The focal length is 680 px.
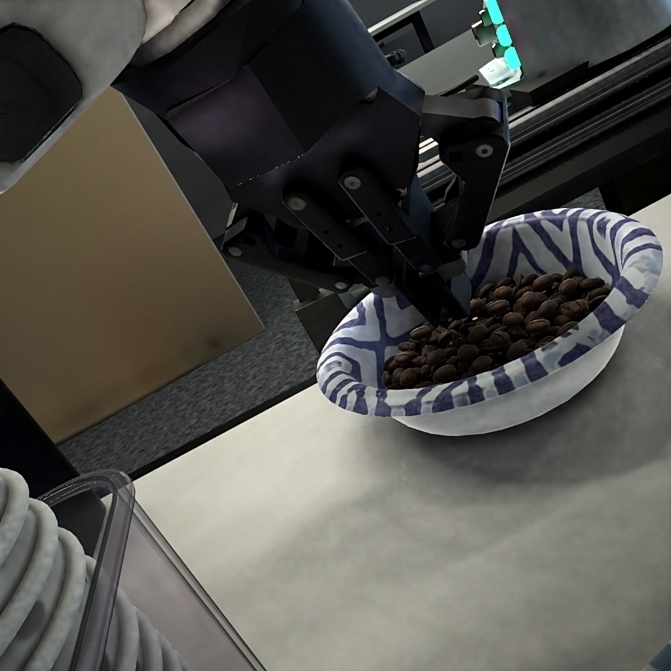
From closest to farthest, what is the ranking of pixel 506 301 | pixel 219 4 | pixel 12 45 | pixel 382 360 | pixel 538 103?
pixel 12 45 → pixel 219 4 → pixel 506 301 → pixel 382 360 → pixel 538 103

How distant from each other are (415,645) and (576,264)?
0.19 metres

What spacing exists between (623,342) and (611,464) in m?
0.07

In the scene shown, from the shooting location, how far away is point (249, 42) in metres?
0.19

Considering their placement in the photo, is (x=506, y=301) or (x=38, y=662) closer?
(x=38, y=662)

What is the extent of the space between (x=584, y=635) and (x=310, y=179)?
0.17m

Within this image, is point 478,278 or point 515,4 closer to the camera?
point 478,278

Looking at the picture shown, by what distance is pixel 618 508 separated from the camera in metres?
0.21

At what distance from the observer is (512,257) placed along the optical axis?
13.58 inches

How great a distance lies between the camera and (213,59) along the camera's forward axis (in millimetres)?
188

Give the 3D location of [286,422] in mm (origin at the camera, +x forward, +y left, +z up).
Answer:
(365, 26, -46)

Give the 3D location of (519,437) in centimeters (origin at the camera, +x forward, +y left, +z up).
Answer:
(26.2, -7.1, -3.9)

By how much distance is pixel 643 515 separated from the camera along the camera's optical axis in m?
0.20

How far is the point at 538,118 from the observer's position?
519 millimetres

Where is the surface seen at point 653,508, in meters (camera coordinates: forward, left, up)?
(0.205, -0.096, -0.052)

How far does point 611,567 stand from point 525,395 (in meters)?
0.07

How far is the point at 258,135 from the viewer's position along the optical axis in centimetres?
20.7

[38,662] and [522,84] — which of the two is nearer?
[38,662]

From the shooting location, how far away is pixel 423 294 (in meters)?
0.30

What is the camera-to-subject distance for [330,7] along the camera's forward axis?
0.20 metres

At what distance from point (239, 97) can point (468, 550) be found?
16.0 centimetres

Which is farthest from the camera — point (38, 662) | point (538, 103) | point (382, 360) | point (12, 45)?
point (538, 103)

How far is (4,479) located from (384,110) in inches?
6.13
